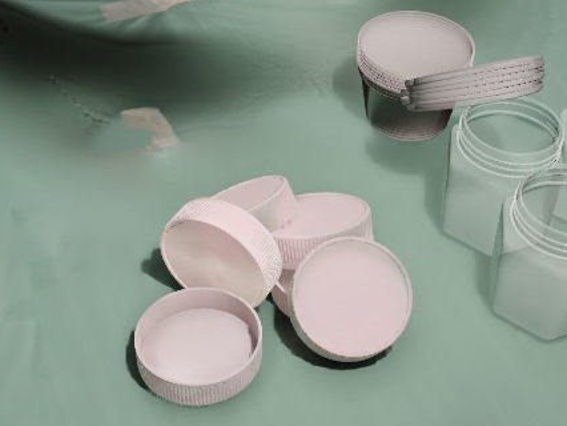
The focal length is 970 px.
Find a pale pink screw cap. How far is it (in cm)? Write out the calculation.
Position in the image: (205, 368)
Opposite edges: (134, 346), (261, 346)
Apparent size = 261 - 134 = 127 px
True size ~ 5.7 cm
Distance from the camera = focal length * true size / apparent size = 970 * 5.7 / 127 = 43.5 cm
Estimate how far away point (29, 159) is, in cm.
54.9
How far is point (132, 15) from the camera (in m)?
0.66
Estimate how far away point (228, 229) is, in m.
0.44
